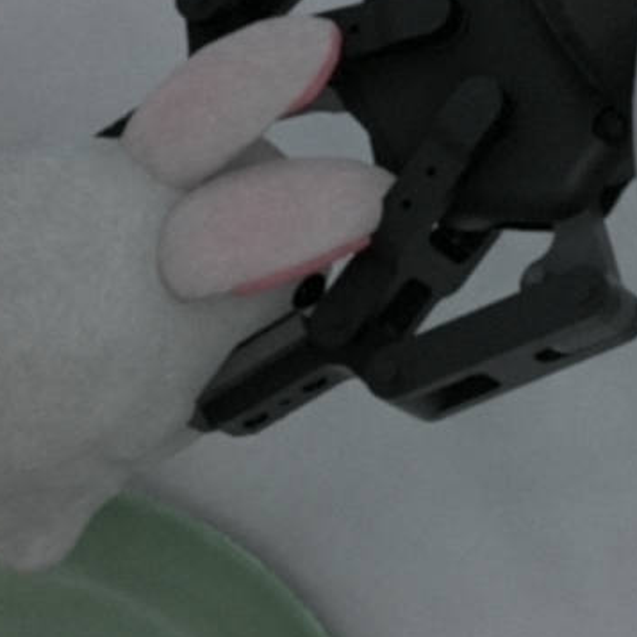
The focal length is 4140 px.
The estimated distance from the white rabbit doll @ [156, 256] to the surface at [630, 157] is 106 mm.
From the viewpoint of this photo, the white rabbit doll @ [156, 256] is 905 mm away.
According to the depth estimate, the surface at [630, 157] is 902 mm from the camera.
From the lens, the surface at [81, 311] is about 897 mm away.
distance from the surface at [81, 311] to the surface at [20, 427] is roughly 29 mm
